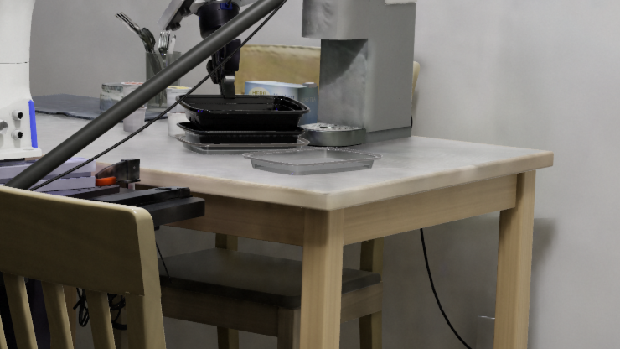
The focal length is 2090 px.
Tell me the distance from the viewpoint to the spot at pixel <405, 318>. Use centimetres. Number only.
424

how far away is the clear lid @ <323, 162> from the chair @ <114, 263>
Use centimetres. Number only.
127

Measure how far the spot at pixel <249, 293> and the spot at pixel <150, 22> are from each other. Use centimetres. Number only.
93

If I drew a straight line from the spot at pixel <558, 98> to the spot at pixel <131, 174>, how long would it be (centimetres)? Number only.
101

